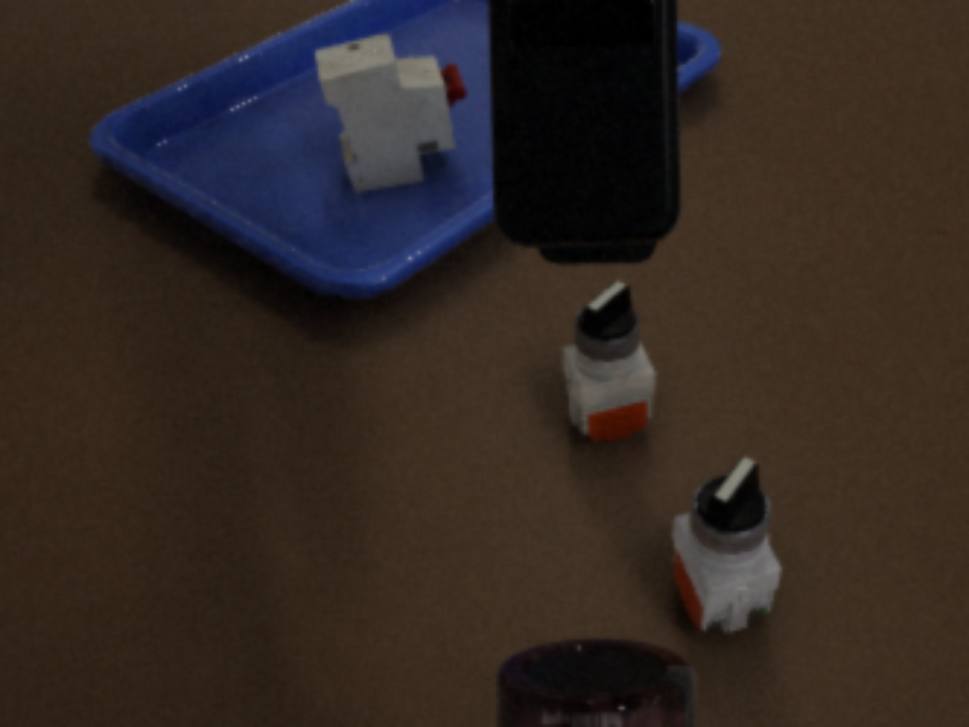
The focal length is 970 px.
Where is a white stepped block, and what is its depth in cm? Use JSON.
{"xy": [369, 100], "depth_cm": 53.5}
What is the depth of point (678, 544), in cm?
36.1
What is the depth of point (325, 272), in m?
0.484
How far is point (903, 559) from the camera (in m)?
0.389
